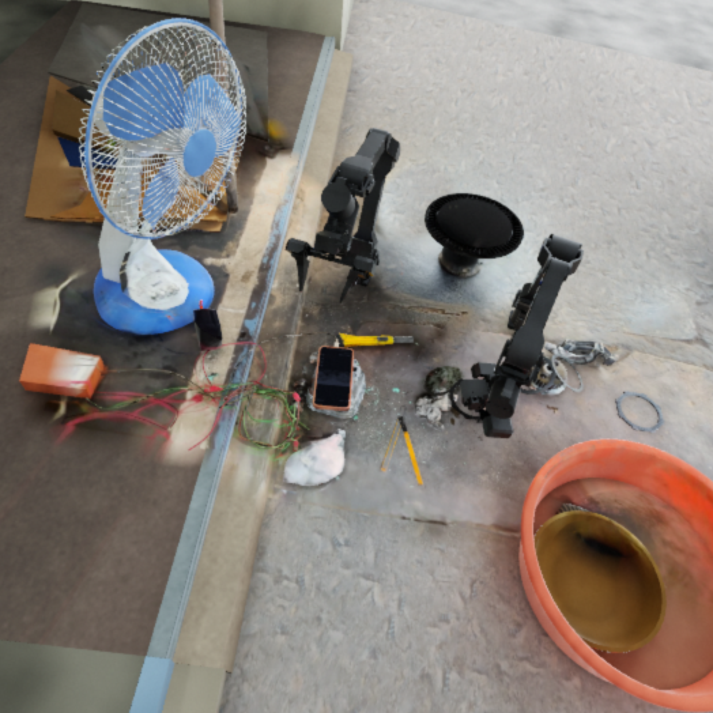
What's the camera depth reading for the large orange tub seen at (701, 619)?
Its depth is about 0.991 m.
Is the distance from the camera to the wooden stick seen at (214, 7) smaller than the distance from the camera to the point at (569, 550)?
Nope.
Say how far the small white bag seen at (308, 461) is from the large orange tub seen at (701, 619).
Straight line: 0.816 m.
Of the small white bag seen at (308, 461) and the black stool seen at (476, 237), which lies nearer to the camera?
That's the small white bag.
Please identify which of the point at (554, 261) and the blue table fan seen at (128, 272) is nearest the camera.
The point at (554, 261) is in front.
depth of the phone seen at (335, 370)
Its depth is about 1.203 m.
